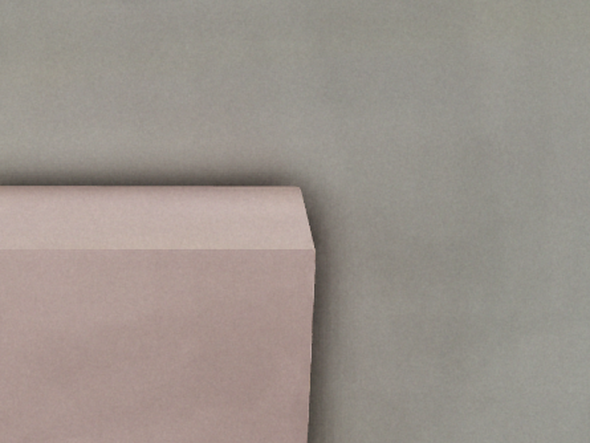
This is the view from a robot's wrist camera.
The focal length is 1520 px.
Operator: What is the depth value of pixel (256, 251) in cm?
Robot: 8.3 centimetres
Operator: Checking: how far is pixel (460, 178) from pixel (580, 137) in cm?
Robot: 0.8 centimetres
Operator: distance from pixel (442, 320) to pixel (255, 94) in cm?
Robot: 1.9 centimetres
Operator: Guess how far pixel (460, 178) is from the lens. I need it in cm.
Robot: 9.2 centimetres
